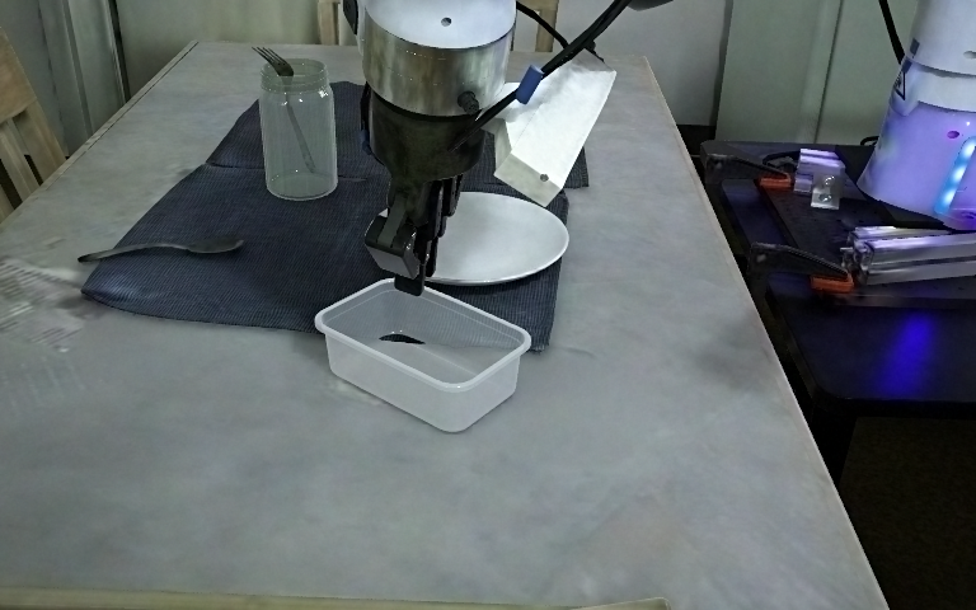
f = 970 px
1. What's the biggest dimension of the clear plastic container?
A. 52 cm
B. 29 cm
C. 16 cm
C
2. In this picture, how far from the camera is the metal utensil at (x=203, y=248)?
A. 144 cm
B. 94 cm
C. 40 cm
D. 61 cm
B
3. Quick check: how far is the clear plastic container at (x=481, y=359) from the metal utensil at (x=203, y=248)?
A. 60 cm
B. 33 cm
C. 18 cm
B
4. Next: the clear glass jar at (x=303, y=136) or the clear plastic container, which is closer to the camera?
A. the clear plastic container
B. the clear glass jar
A
